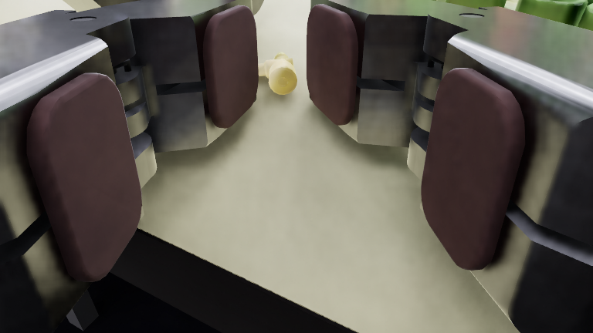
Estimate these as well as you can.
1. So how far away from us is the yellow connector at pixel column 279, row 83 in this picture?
15 cm.
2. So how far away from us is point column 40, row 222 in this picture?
6 cm.
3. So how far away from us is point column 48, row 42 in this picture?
7 cm.
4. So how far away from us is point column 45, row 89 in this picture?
6 cm.
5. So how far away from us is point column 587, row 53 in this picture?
6 cm.
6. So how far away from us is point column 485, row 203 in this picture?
6 cm.
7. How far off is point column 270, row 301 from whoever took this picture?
9 cm.
